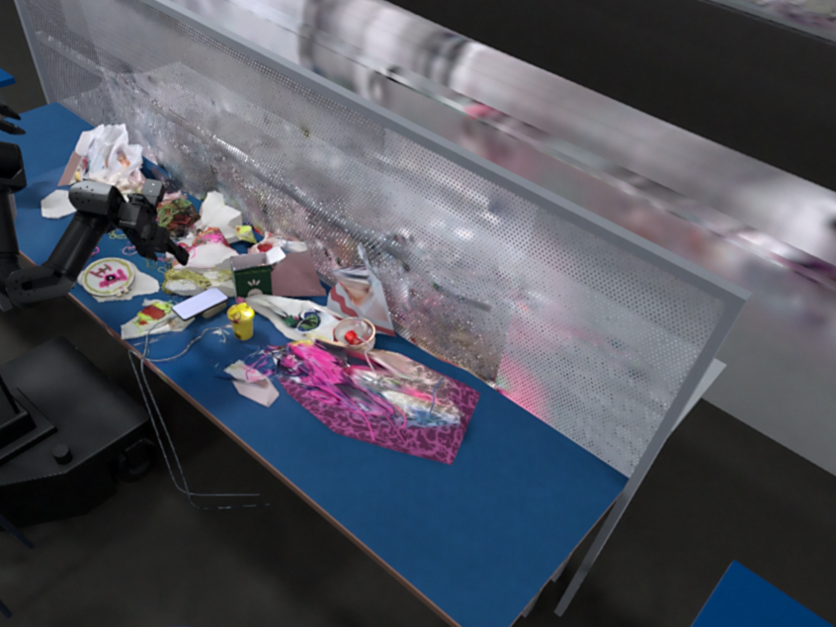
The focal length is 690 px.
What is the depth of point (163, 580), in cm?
230.7
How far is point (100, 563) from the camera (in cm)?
233.0
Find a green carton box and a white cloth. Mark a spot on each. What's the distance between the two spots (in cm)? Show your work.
Green carton box: pixel (251, 271), depth ~ 202.4 cm
White cloth: pixel (208, 261), depth ~ 210.9 cm
Difference in the image plane ~ 15.9 cm
Depth difference = 210.9 - 202.4 = 8.5 cm
Distance = sqrt(difference in the image plane**2 + depth difference**2) = sqrt(15.9**2 + 8.5**2) = 18.0 cm
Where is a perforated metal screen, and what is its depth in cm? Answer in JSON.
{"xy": [545, 198], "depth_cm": 144.4}
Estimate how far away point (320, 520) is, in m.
2.497
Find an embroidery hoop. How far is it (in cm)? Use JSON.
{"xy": [108, 277], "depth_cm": 212.1}
